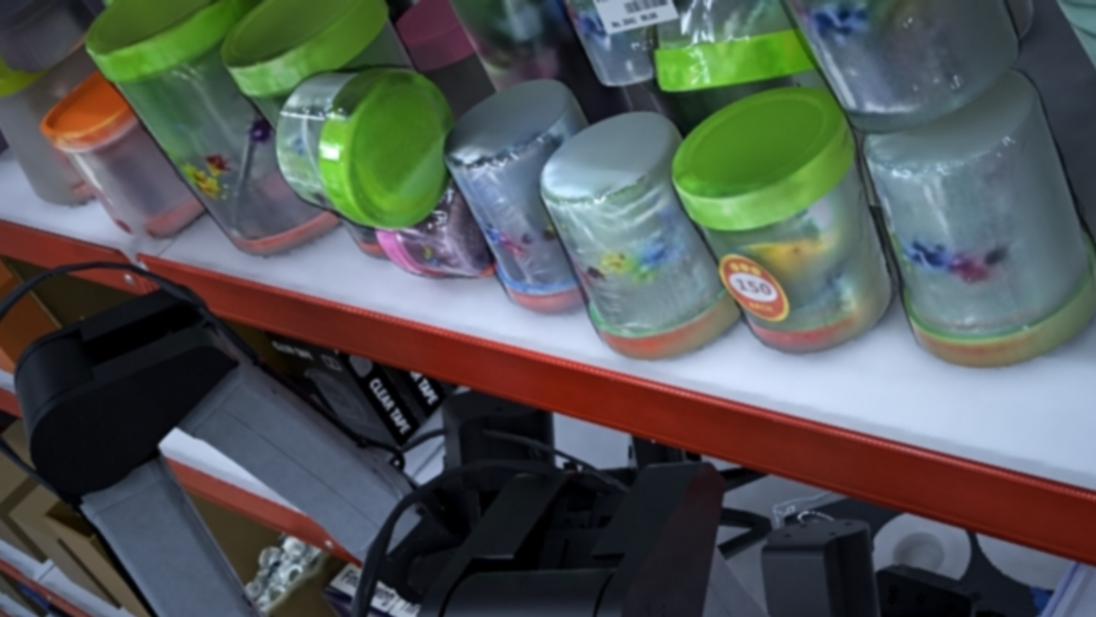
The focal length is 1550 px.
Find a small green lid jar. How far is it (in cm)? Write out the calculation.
Position in the image: (382, 123)
Edges: (360, 226), (368, 65)
Size in the image = sqrt((368 - 360)**2 + (226 - 65)**2) = 161 px
True size ~ 8.9 cm
Depth = focal length * true size / size in the image = 1550 * 8.9 / 161 = 85.7 cm
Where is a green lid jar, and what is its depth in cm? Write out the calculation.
Position in the image: (788, 220)
Edges: (733, 102), (852, 340)
Size in the image = sqrt((852 - 733)**2 + (340 - 102)**2) = 266 px
True size ~ 13.0 cm
Depth = focal length * true size / size in the image = 1550 * 13.0 / 266 = 75.8 cm
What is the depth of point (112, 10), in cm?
105.8
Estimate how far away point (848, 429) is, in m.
0.694
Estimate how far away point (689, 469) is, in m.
0.627
